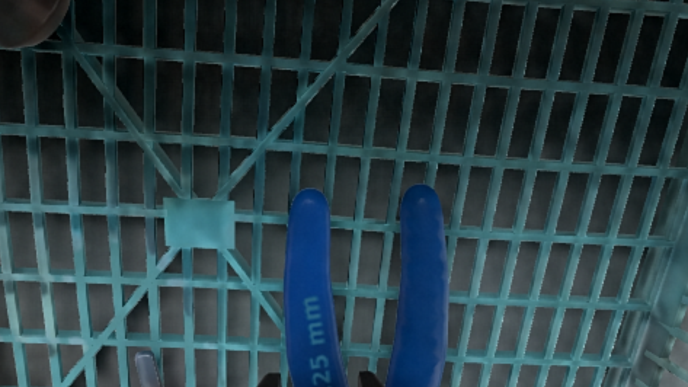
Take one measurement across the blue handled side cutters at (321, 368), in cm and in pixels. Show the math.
Actual span: about 1.5 cm
Opposite edges: (289, 373), (344, 365)
Apparent span = sqrt((344 - 289)^2 + (373 - 365)^2) = 56 px
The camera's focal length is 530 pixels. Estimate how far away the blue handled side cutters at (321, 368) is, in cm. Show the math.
Distance from the camera = focal length * actual span / apparent span = 530 * 1.5 / 56 = 14.2 cm
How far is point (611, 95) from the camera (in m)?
0.129
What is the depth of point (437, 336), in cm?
13.9
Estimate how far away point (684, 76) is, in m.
0.129
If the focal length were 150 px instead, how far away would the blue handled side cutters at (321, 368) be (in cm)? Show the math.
Distance from the camera = focal length * actual span / apparent span = 150 * 1.5 / 56 = 4.0 cm
